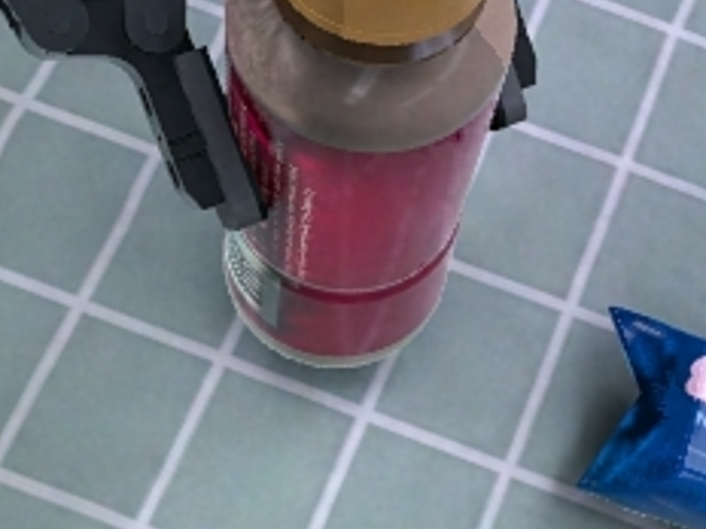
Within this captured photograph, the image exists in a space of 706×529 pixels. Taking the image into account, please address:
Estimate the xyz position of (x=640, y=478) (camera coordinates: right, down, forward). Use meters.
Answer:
(0.067, 0.050, 0.418)

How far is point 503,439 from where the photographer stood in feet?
1.482

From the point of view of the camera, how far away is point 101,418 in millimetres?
450

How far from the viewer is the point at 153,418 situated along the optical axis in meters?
0.450

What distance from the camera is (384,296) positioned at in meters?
0.405

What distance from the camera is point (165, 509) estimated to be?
44.1cm

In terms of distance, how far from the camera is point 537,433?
45.3cm

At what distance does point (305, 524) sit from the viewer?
44.1 centimetres

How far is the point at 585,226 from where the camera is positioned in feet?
1.566

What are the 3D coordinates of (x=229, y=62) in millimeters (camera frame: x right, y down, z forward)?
(-23, -38, 341)

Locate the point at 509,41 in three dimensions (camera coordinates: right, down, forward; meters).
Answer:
(0.029, -0.042, 0.336)

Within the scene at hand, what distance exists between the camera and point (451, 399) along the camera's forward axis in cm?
45.6
